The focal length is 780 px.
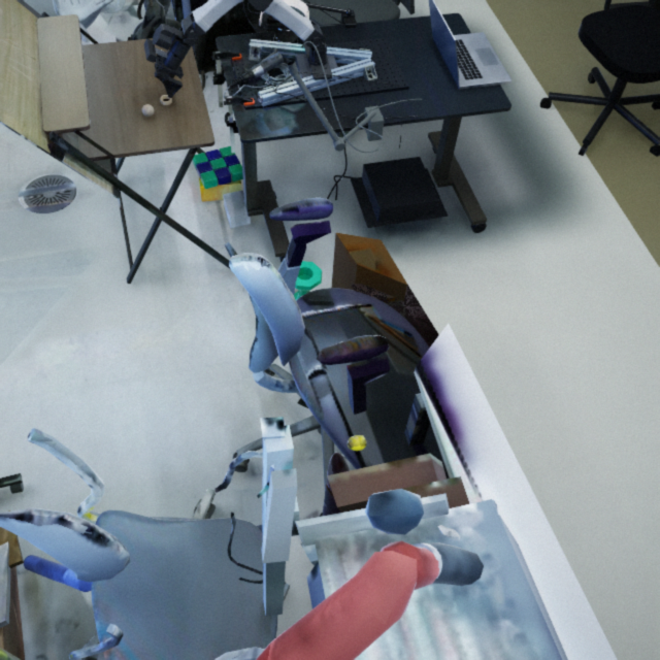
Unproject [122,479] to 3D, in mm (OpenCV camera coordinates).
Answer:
(-718, 515, 2708)

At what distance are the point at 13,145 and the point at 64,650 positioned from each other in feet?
7.648

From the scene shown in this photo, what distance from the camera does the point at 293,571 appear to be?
8.358 feet

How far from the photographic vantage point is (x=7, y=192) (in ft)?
11.414

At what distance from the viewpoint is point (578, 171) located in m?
3.739

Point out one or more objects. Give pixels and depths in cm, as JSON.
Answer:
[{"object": "laptop", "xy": [472, 68], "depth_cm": 295.1}]

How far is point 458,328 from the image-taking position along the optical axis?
315.8 centimetres

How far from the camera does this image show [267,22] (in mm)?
2967

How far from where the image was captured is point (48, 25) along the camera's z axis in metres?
2.830

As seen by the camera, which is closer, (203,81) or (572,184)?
(572,184)

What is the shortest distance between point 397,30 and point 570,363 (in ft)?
4.862

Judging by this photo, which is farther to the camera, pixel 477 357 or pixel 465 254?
pixel 465 254

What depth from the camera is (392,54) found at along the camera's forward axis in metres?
2.986

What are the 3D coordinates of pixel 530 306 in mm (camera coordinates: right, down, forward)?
(830, -96, 3241)

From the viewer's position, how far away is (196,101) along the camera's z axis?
2827mm

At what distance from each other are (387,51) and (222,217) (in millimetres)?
1007

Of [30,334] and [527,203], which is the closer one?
[30,334]

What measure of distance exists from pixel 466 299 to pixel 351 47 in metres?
1.098
